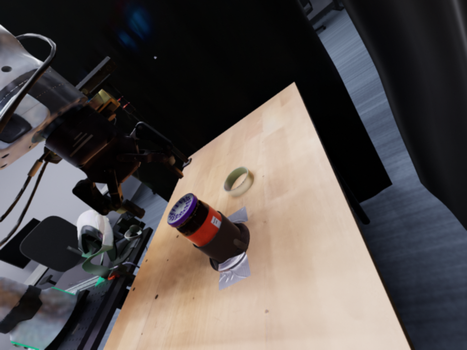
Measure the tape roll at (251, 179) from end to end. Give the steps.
Physical span ≈ 8.1 cm
Edges: (228, 193), (249, 170)
Span in the image = √((249 - 228)² + (193 - 170)²) = 31 px
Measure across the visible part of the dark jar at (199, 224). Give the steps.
Physical span ≈ 6.9 cm
Edges: (188, 239), (212, 207)
Span in the image = √((212 - 188)² + (239 - 207)²) = 40 px
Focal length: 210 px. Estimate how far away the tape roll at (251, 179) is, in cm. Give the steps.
Distance from the camera = focal length · physical span / span in the image = 210 · 8.1 / 31 = 54.9 cm
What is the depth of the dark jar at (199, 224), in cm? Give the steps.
Distance from the camera = focal length · physical span / span in the image = 210 · 6.9 / 40 = 36.2 cm
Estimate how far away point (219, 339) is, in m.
0.312
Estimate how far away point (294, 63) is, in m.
0.826
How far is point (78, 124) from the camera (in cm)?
26.0
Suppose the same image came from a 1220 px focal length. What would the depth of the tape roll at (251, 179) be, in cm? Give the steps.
Distance from the camera = focal length · physical span / span in the image = 1220 · 8.1 / 31 = 318.8 cm
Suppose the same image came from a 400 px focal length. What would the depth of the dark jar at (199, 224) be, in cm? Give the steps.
Distance from the camera = focal length · physical span / span in the image = 400 · 6.9 / 40 = 69.0 cm
